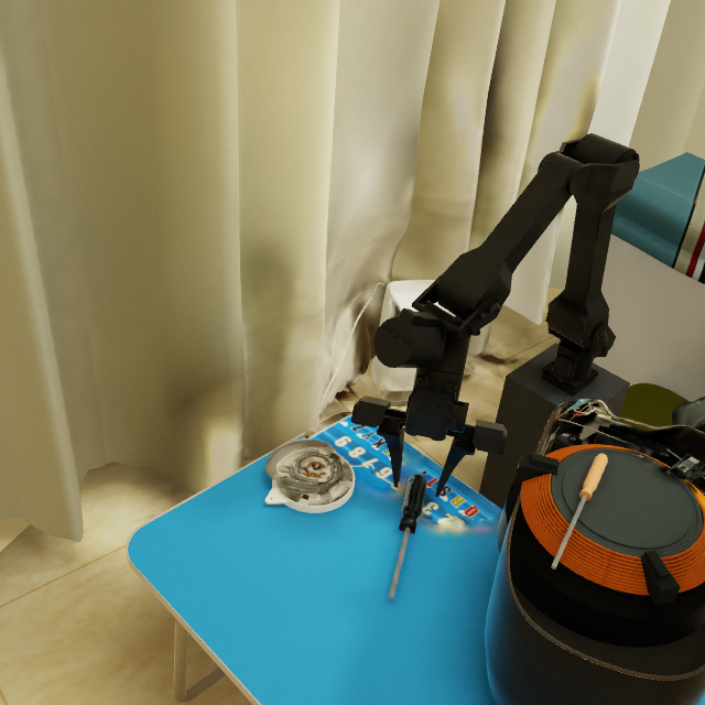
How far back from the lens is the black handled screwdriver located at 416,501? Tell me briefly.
The black handled screwdriver located at 416,501 has a depth from the camera of 1.039 meters.
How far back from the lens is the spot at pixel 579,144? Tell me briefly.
The spot at pixel 579,144 has a depth from the camera of 1.034 meters.
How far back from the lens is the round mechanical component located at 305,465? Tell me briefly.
The round mechanical component located at 305,465 has a depth from the camera of 1.069 meters.
